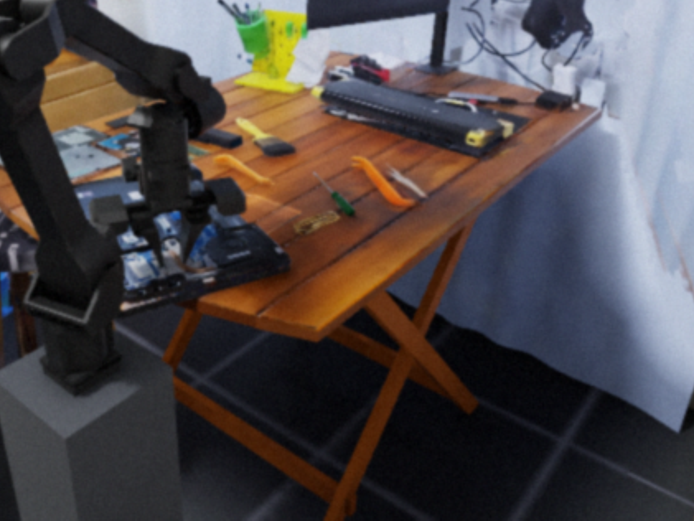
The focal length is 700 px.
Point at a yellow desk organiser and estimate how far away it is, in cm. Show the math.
Position in the image: (286, 28)
Edges: (267, 88), (281, 11)
Size in the image = sqrt((281 - 267)^2 + (88 - 11)^2) = 78 px
Real size: about 18.8 cm
Depth = focal length * real size / size in the image = 700 * 18.8 / 78 = 168.7 cm
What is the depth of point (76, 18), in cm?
61.1
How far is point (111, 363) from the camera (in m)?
0.750
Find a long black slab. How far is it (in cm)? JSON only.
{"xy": [412, 134], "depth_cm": 138.5}
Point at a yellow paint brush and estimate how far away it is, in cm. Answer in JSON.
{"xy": [262, 140], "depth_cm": 134.1}
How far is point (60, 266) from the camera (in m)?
0.694
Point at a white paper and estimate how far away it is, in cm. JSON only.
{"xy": [309, 70], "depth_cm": 167.0}
